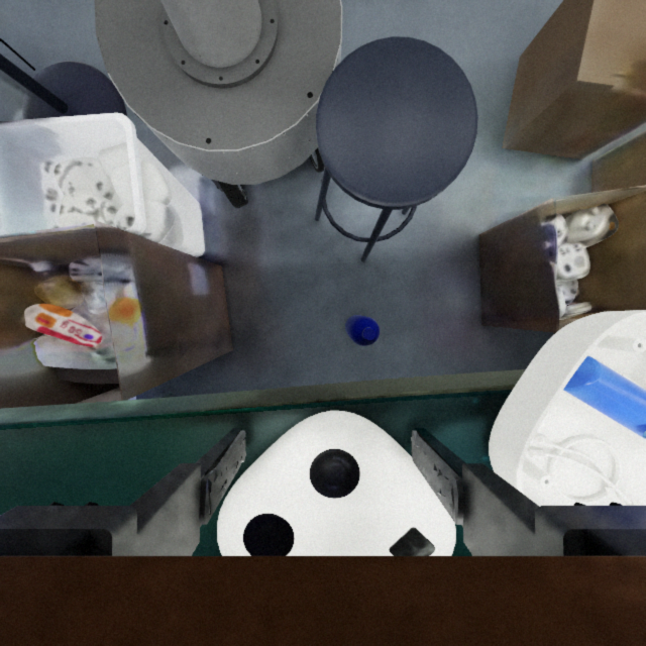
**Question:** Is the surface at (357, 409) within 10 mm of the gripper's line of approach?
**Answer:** no

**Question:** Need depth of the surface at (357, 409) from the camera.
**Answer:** ~123 mm

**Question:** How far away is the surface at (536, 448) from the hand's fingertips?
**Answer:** ~108 mm

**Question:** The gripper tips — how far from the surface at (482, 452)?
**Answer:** ~83 mm

